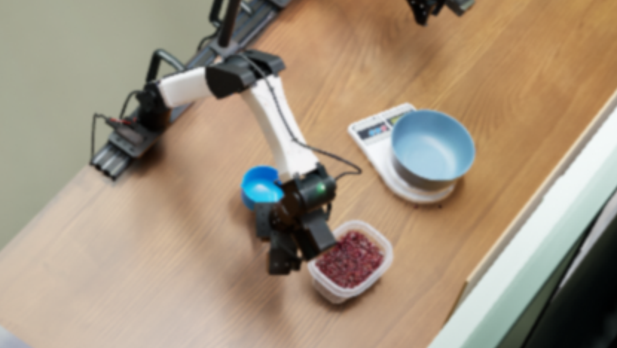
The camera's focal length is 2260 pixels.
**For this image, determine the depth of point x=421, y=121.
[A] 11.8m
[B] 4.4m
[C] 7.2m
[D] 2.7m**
[B]

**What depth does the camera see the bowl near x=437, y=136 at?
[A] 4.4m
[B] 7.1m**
[A]

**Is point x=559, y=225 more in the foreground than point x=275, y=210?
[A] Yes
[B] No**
[A]

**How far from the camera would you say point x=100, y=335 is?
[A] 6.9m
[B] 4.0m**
[B]

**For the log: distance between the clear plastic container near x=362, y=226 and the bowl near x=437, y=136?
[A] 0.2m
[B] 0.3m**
[B]

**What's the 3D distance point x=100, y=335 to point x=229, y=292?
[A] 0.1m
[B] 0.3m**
[B]

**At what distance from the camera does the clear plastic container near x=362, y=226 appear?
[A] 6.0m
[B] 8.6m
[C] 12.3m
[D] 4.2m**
[D]

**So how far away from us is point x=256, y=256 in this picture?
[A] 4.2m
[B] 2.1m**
[A]

